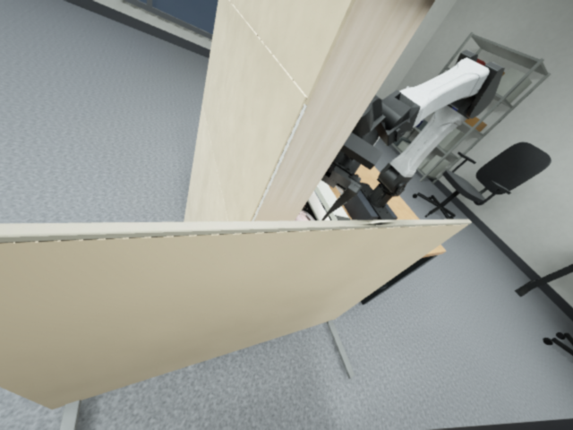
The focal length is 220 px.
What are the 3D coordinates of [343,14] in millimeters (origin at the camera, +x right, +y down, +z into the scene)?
(48, -165, 175)

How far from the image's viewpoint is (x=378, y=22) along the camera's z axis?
18.3 cm

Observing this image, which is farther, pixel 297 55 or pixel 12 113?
pixel 12 113

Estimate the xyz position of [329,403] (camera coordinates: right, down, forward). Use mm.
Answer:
(182, 748, 857)

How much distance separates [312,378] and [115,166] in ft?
4.647

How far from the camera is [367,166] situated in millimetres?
352

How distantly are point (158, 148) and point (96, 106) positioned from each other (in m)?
0.482

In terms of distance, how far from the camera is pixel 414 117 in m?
0.405

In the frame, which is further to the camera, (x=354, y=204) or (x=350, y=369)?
(x=350, y=369)

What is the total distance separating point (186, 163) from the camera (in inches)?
58.37

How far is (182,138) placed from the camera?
5.388 feet

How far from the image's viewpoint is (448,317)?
1.449 m

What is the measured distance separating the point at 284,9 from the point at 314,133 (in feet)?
0.519

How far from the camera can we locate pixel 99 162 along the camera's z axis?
4.048 feet

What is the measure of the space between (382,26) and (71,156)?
1525 millimetres

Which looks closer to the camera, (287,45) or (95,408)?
(287,45)

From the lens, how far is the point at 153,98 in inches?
72.46

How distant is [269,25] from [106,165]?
1.300 metres

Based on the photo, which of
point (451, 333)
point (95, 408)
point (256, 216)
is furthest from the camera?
point (451, 333)

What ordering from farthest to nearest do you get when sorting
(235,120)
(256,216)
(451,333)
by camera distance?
(451,333)
(235,120)
(256,216)

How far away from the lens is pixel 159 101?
72.85 inches

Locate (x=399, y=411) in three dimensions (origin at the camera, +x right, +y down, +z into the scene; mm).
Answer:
(510, 869, 925)

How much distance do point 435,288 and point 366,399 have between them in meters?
1.107
